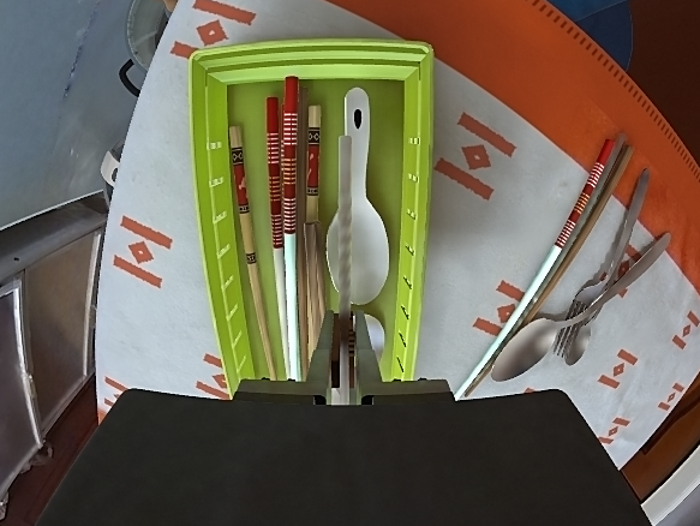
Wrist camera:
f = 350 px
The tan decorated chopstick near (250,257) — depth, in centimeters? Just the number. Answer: 21.0
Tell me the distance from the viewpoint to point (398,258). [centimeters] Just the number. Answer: 22.1
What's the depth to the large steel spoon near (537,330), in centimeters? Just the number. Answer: 24.8
